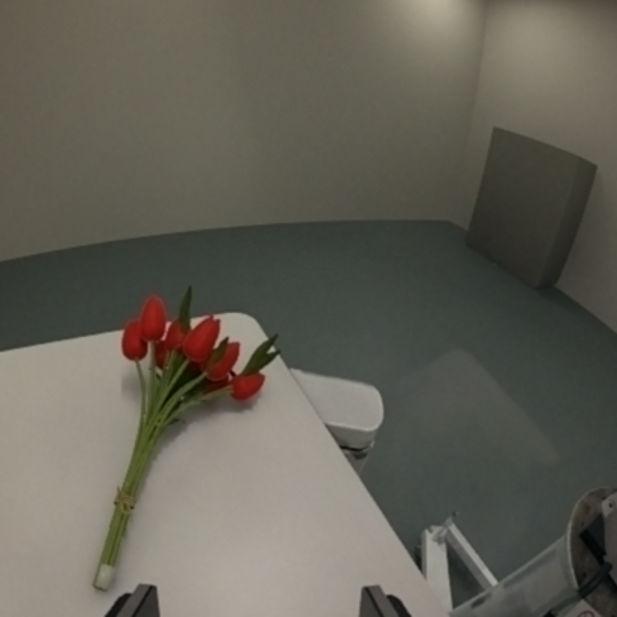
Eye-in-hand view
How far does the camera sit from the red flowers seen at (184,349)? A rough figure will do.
38 cm
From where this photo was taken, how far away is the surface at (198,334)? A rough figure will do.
39 cm
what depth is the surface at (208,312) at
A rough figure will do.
195 cm
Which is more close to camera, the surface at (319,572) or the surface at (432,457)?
the surface at (319,572)
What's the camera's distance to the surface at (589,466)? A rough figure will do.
133 cm
